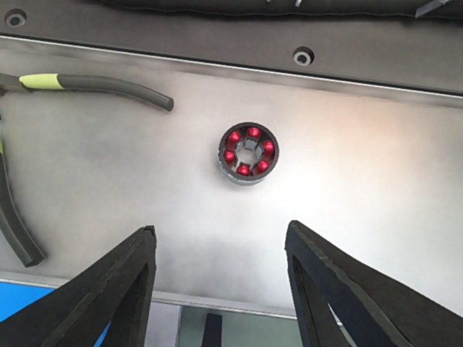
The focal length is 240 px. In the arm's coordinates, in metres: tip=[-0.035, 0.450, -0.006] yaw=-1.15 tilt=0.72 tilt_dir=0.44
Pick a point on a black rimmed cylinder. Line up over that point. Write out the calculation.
Black rimmed cylinder: pixel (239, 177)
Going straight down, the gripper lands at: (222, 228)
Offset right in the image ~ 0.010 m
Offset up in the image ~ 0.028 m
Image right, in the arm's axes = (cos(yaw), sin(yaw)) = (cos(-1.15), sin(-1.15)) = (0.408, -0.913)
Image up, in the arm's axes = (-sin(yaw), cos(yaw)) = (0.913, 0.408)
Move = offset right * image right + offset up * image up = 0.010 * (0.408, -0.913) + 0.028 * (0.913, 0.408) = (0.030, 0.002) m
Goal = tip + move = (-0.035, 0.450) + (0.030, 0.002) = (-0.005, 0.452) m
Distance to move = sqrt(0.030**2 + 0.002**2) = 0.030 m
Lined up to begin with (within 0.02 m)? 0.030 >= 0.02, so no
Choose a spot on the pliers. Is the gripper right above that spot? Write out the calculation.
Pliers: pixel (126, 87)
Going straight down, the gripper lands at: (222, 228)
Offset right in the image ~ -0.059 m
Offset up in the image ~ 0.092 m
Image right, in the arm's axes = (cos(yaw), sin(yaw)) = (cos(-1.15), sin(-1.15)) = (0.408, -0.913)
Image up, in the arm's axes = (-sin(yaw), cos(yaw)) = (0.913, 0.408)
Move = offset right * image right + offset up * image up = -0.059 * (0.408, -0.913) + 0.092 * (0.913, 0.408) = (0.060, 0.091) m
Goal = tip + move = (-0.035, 0.450) + (0.060, 0.091) = (0.025, 0.541) m
Distance to move = sqrt(0.060**2 + 0.091**2) = 0.109 m
Lined up (within 0.02 m)? 0.109 >= 0.02, so no
